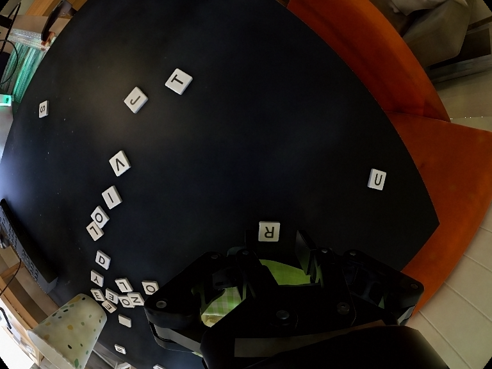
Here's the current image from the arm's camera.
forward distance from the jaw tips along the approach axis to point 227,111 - 0.02 metres
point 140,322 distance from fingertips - 0.22 metres
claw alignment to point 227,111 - left by 0.04 metres / up by 0.11 metres
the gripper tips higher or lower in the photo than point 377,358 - higher
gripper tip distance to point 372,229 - 0.11 metres
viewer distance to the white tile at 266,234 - 0.18 metres
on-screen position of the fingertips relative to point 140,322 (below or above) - above
